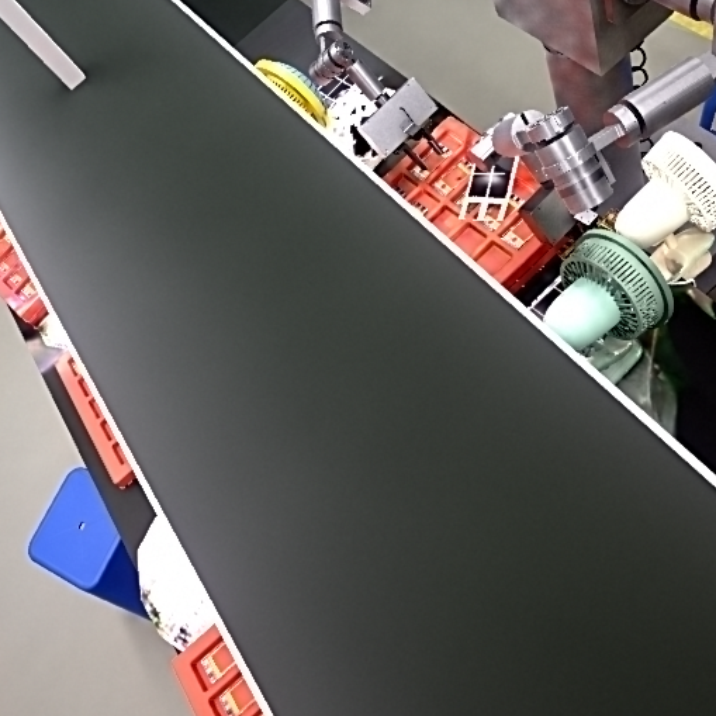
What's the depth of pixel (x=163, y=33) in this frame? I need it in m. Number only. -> 1.55
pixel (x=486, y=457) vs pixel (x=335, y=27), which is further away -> pixel (x=335, y=27)
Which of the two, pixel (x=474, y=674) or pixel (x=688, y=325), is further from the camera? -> pixel (x=688, y=325)
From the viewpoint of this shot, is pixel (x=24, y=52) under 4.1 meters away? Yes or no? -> yes
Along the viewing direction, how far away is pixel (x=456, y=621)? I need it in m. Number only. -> 0.86
